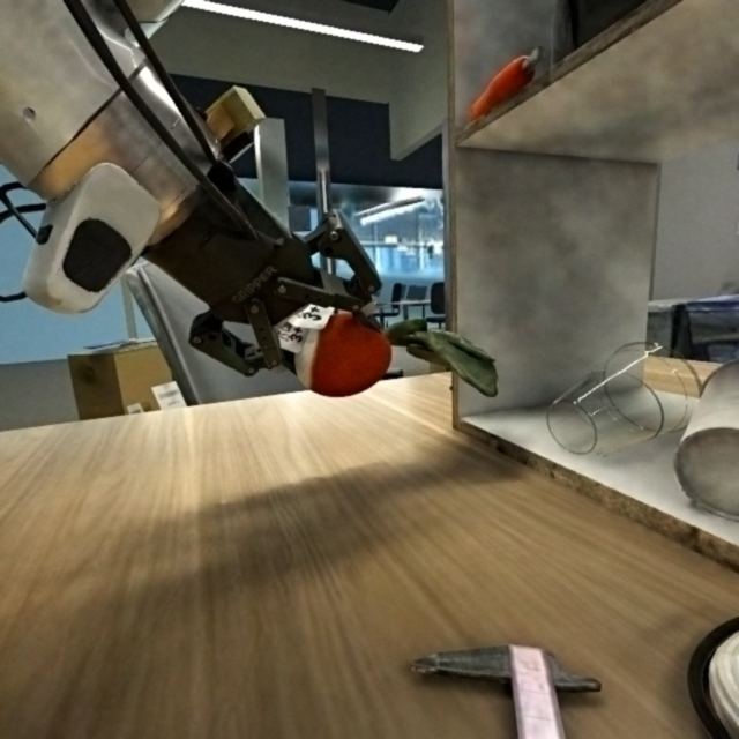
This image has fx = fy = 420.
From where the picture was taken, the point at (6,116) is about 17.1 centimeters away.
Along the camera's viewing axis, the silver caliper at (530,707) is 15.3 centimeters out.
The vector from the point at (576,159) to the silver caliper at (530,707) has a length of 52.2 centimeters.
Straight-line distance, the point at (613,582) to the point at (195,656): 21.3 centimeters.
